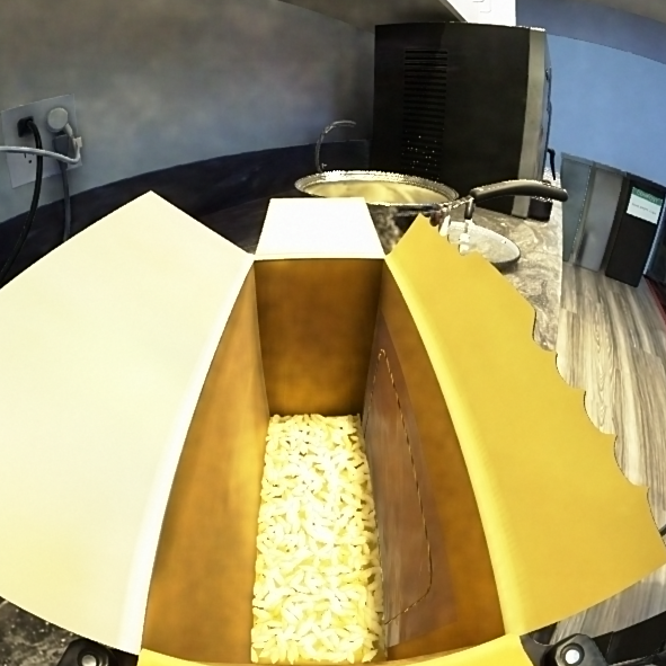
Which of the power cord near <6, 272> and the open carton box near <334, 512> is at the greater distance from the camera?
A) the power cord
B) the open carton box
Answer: A) the power cord
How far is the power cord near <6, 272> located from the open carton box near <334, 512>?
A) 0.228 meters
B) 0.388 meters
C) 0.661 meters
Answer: B) 0.388 meters
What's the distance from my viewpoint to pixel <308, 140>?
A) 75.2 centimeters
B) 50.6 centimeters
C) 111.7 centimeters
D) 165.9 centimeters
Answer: A) 75.2 centimeters
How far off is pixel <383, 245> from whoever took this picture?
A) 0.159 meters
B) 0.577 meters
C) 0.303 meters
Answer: C) 0.303 meters
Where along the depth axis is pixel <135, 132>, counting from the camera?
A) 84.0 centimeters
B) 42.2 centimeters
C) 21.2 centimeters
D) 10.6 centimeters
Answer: B) 42.2 centimeters
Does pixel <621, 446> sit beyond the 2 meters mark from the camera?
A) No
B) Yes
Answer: A) No
